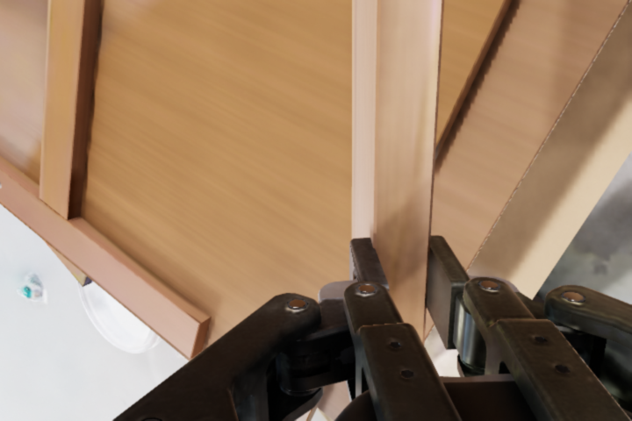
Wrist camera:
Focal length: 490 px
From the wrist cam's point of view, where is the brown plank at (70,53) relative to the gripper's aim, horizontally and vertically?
left by 247 mm, then up by 65 mm

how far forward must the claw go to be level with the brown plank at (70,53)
321 mm

